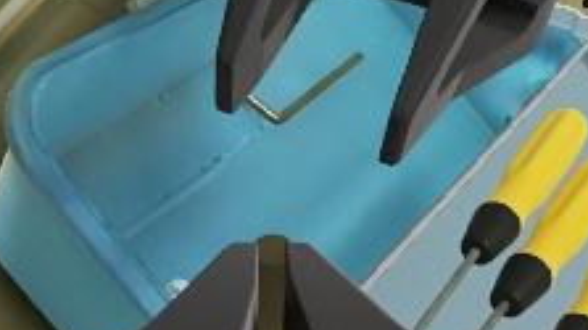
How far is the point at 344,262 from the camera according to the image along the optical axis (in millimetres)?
355

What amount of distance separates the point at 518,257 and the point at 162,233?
0.121 meters

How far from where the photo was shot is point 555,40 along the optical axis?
1.375 feet

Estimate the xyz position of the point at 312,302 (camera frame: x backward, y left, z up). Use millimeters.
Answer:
(-70, -1, -11)

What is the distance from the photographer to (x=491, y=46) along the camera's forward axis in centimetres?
18.8

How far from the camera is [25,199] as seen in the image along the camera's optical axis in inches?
9.47

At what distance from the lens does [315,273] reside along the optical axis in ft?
0.261

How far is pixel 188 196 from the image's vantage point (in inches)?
12.88

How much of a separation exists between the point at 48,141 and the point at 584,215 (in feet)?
0.587

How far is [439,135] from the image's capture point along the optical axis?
16.93 inches

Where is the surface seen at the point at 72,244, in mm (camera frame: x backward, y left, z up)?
(-237, 59, -21)

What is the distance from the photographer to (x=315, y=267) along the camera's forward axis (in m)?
0.082

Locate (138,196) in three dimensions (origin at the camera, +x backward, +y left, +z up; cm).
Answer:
(-31.4, 5.5, -1.1)

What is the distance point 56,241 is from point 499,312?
13.2cm

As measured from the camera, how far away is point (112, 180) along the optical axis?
311mm

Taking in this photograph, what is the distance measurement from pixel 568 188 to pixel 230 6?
200mm
